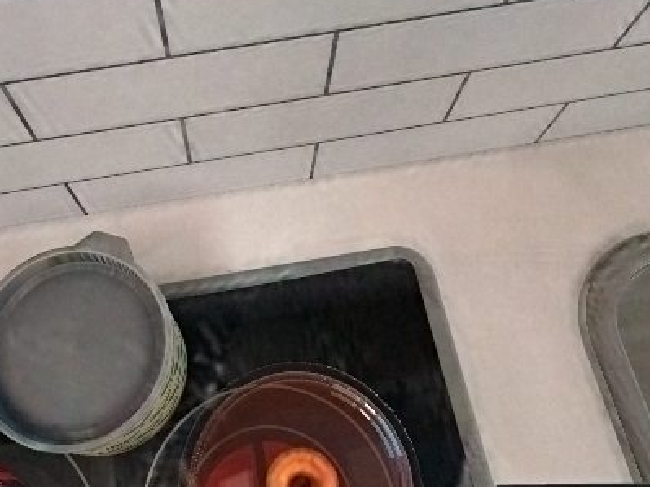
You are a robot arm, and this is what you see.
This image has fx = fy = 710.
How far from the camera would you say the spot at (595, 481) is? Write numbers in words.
Two hundred eighty-two millimetres
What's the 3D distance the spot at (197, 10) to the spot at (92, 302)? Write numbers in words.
One hundred eight millimetres
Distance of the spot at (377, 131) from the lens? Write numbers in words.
Two hundred seventy-six millimetres
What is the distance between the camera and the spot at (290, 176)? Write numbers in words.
Three hundred one millimetres
